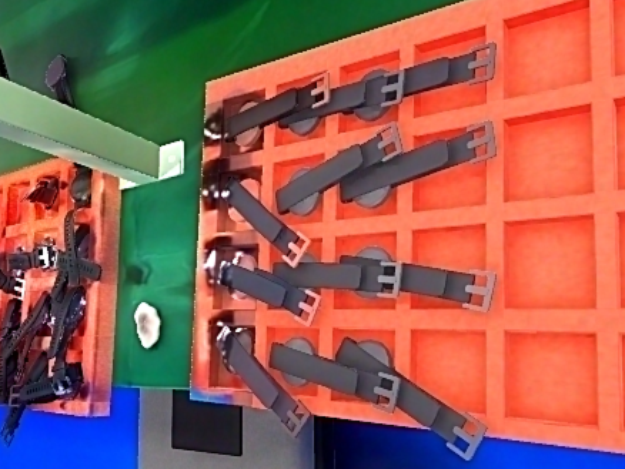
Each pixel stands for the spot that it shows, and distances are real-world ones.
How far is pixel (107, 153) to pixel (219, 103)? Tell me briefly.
Estimated: 5.1 inches.
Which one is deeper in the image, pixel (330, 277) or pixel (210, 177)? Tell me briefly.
Pixel (210, 177) sits farther back.
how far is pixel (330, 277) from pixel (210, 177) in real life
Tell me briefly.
Just about 7.2 inches.
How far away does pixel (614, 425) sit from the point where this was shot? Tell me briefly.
Estimated at 14.6 inches.
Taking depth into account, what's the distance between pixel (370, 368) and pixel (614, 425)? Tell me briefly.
My estimate is 6.5 inches.
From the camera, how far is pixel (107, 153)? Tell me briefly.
The depth is 23.4 inches.
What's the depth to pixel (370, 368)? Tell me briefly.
That's 17.8 inches.
